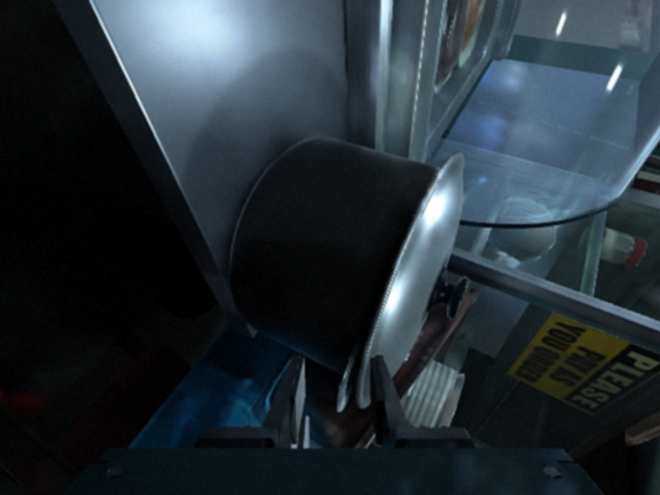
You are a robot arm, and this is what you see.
**Okay, how far behind the dark pot at (327, 239) does the point at (322, 370) sit in inches? Answer in JSON.**
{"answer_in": 9.4}

**Okay, how far behind the small steel lid at (414, 276) does the white bowl at (455, 400) sit in inches? Answer in JSON.**
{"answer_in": 16.2}

**Okay, how far behind the point at (204, 31) does the point at (332, 366) sit in inches? Answer in JSON.**
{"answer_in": 4.7}

**Okay, how far behind the point at (172, 26) does the point at (95, 241) sit in inches? Answer in JSON.**
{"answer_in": 33.4}

**Estimate depth: the point at (130, 84). Measure in inches. Answer in JSON.**
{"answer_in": 10.8}

**How far is the point at (374, 81) away from the small steel lid at (414, 276) in inches? Answer in JSON.**
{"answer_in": 12.9}

